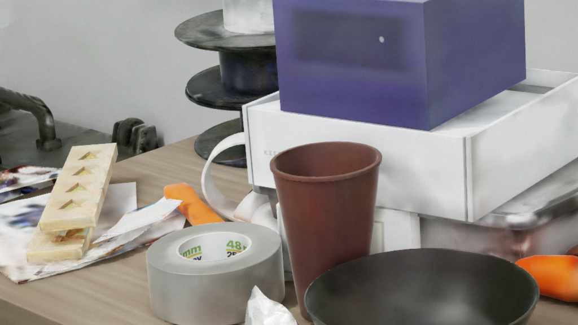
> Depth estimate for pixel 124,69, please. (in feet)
~7.2 ft
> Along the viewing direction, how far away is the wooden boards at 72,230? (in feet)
~4.6 ft
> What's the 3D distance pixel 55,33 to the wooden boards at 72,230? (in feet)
~3.1 ft
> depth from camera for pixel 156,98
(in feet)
~7.1 ft
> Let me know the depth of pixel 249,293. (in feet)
~4.0 ft
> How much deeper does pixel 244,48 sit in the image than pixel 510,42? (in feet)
~0.8 ft
